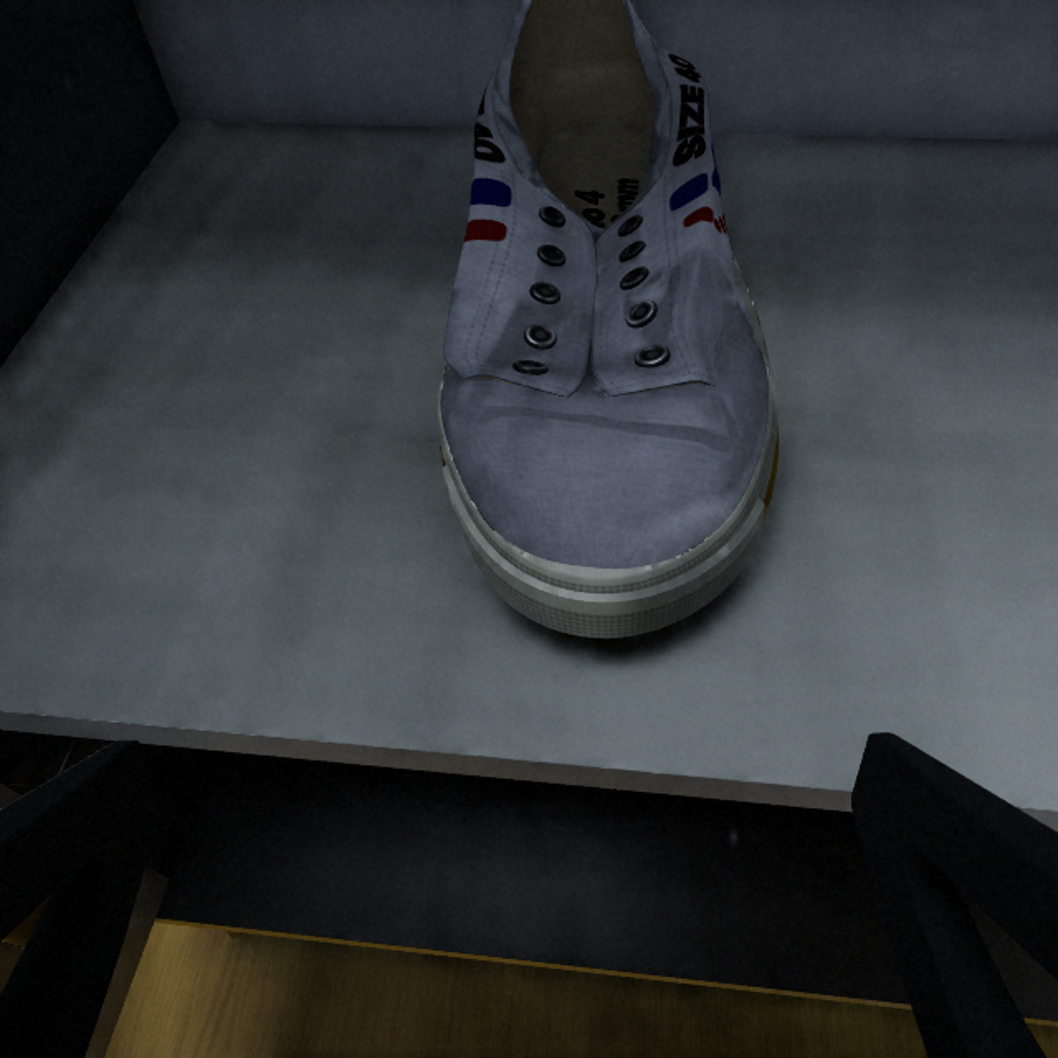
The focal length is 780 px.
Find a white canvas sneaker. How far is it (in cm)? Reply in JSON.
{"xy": [665, 442], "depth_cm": 18.4}
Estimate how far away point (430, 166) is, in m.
0.345
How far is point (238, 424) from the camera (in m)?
0.255
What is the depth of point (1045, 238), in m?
0.300
